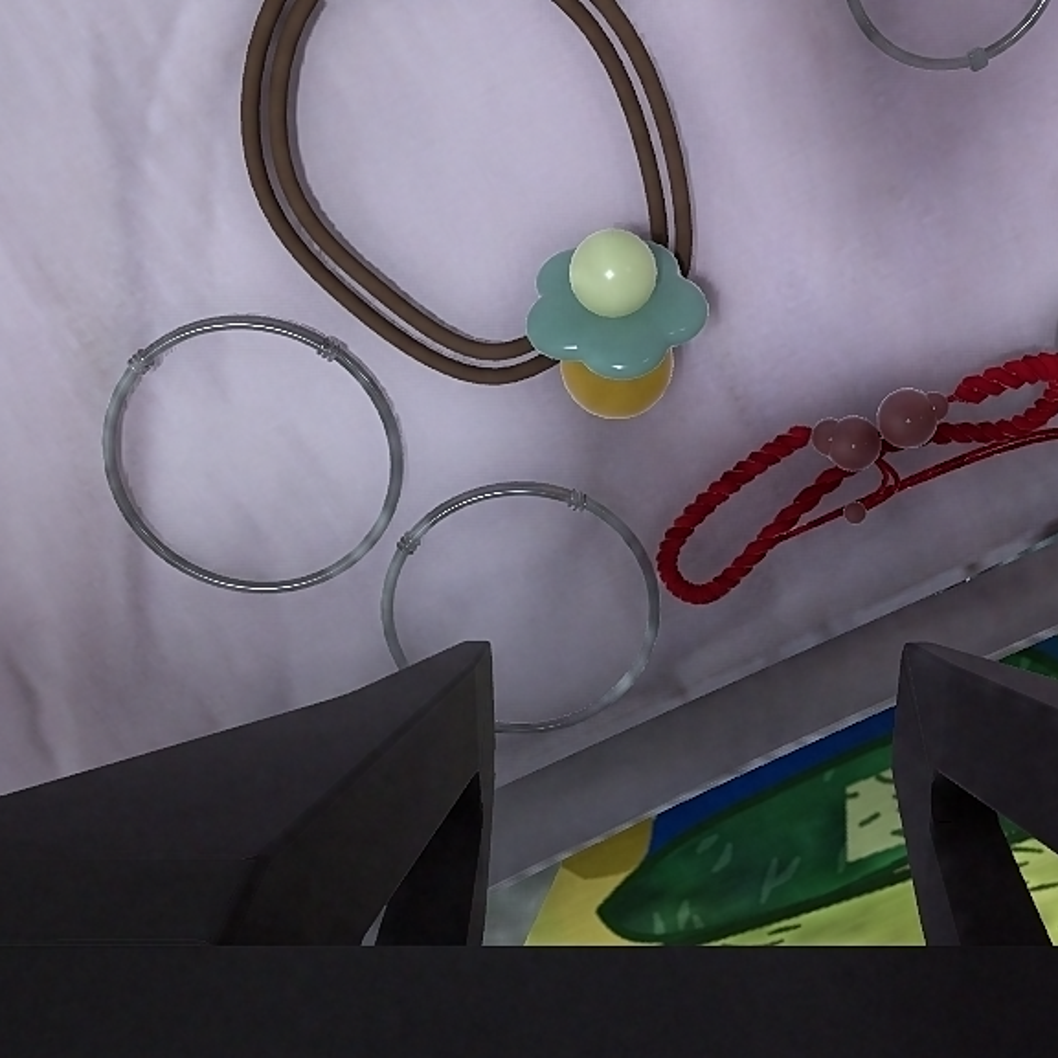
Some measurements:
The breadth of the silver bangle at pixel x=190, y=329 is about 1.8 inches.
